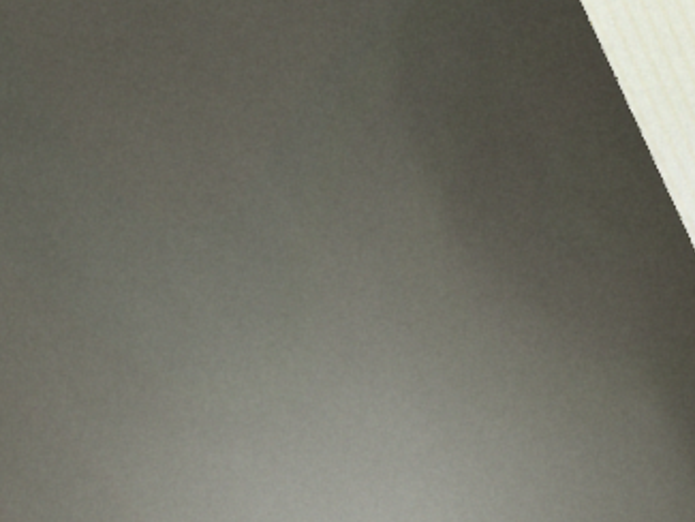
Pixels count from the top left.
Input: Give me the depth of the point at x=182, y=289. In metres, please. Number only.
Output: 0.342
Input: Can you tell if the point at x=516, y=495 is more than 0.7 m away from the camera? True or false?
Output: false
Input: From the camera, how far is the point at x=649, y=206, in metres? Number only.
Output: 0.336
Input: What's the distance from my viewpoint to the point at x=246, y=75, in metres? Number only.
Output: 0.323
Input: i need the depth for the point at x=236, y=285
In metres, please. Number only.
Output: 0.341
Input: If I drew a straight line from the point at x=236, y=285 to the point at x=510, y=9, how long would it be, in metres? Number only.
Output: 0.091
Input: what depth is the point at x=510, y=9 at
In metres, please. Number only.
Output: 0.319
Input: distance camera the point at x=283, y=461
In metres, please. Number only.
Output: 0.359
